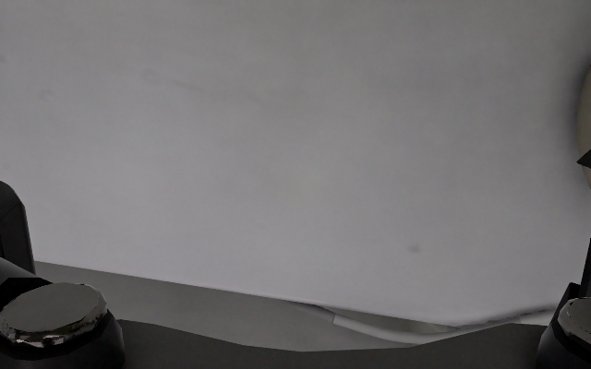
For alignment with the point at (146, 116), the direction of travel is left.
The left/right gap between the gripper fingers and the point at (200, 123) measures 4.5 cm to the left.
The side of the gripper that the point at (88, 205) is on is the left.
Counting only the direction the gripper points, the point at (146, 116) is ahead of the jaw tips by 12.9 cm.
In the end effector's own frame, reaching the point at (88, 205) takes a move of 11.4 cm to the left, 6.2 cm down and 15.5 cm forward.
